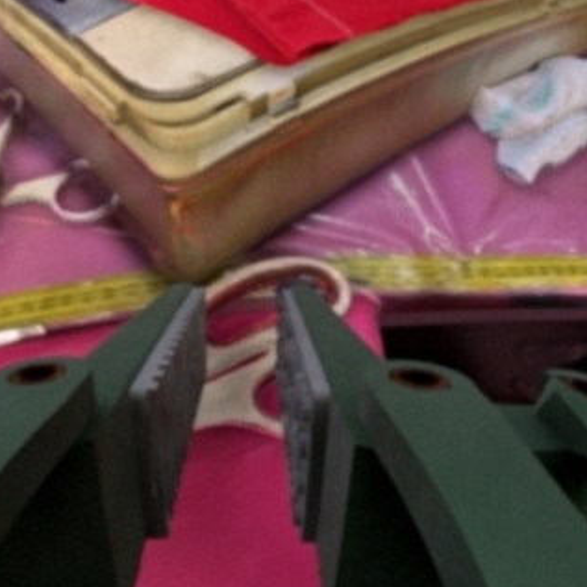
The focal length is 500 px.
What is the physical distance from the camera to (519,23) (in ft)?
0.740

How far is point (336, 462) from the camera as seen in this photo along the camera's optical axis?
0.164 feet

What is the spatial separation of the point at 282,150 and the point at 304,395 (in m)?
0.143

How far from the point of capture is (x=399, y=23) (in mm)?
184

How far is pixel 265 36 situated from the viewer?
0.169 metres

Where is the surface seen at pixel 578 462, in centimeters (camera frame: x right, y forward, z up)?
(2.9, 4.3, -1.5)

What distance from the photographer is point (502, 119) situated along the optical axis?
0.275 m

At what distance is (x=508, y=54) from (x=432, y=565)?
29.0 centimetres

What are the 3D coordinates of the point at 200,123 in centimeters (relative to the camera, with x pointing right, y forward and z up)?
(-2.8, 15.6, 5.6)

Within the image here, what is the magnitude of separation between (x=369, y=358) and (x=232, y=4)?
0.558ft

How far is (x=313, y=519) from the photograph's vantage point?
59 mm

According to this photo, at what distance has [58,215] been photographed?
0.746ft

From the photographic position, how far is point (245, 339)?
0.205 metres
